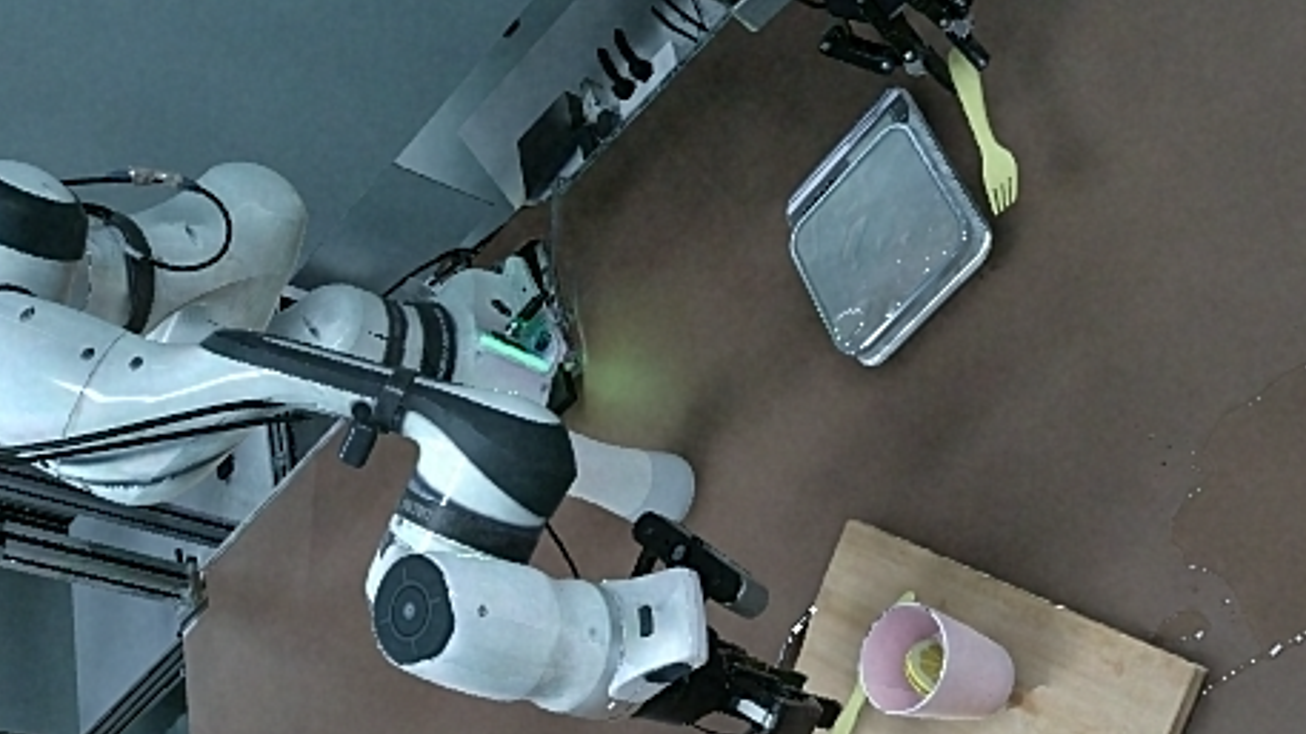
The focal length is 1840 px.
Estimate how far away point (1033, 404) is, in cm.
131.4
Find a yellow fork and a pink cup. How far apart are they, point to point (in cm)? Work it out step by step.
Yellow fork: at (1004, 169), depth ~ 130.8 cm
Pink cup: at (987, 669), depth ~ 122.6 cm
Offset in the image plane ~ 35.1 cm
Depth offset = 130.8 - 122.6 = 8.2 cm
Total distance = sqrt(offset in the image plane**2 + depth offset**2) = sqrt(35.1**2 + 8.2**2) = 36.0 cm
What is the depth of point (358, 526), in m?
2.030
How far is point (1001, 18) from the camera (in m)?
1.423
